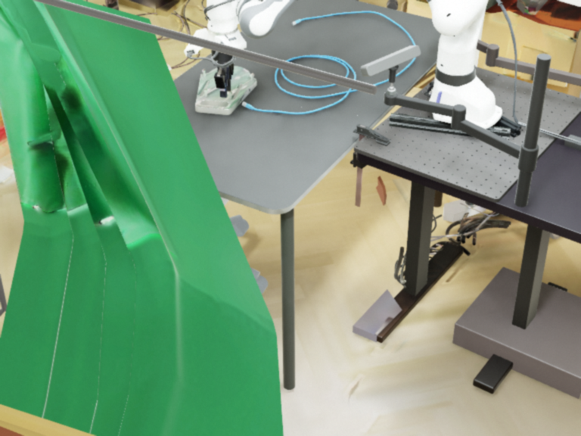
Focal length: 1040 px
Check the photo: how much farther is the point at 415,19 than the blue cable near 317,110?

approximately 54 cm

Depth estimate for the point at 340,97, please.

approximately 335 cm

what is distance of the point at 189,91 to the camera

approximately 338 cm

